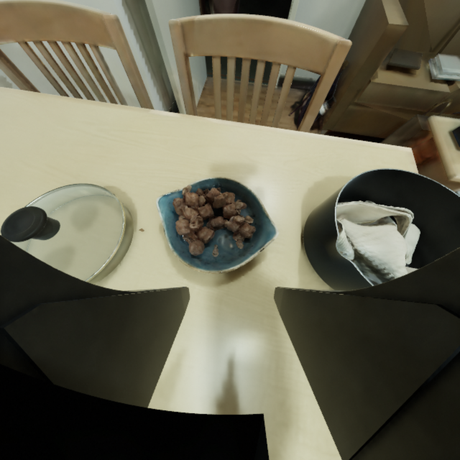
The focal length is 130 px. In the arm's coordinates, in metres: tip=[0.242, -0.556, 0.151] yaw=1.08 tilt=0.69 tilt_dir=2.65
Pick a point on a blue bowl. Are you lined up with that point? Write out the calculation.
Blue bowl: at (233, 256)
Going straight down, the gripper lands at: (230, 282)
Gap right in the image ≈ 0.006 m
Gap up in the image ≈ 0.044 m
Image right, in the arm's axes = (cos(yaw), sin(yaw)) = (cos(1.08), sin(1.08)) = (0.471, 0.882)
Image up, in the arm's axes = (-sin(yaw), cos(yaw)) = (-0.882, 0.471)
Move = gap right × image right + gap up × image up = 0.006 × (0.471, 0.882) + 0.044 × (-0.882, 0.471) = (-0.036, 0.026) m
Target = tip + move = (0.242, -0.556) + (-0.036, 0.026) = (0.206, -0.530) m
Length of the move = √((-0.036)² + 0.026²) = 0.044 m
Lined up (within 0.02 m)? 0.044 ≥ 0.02, so no
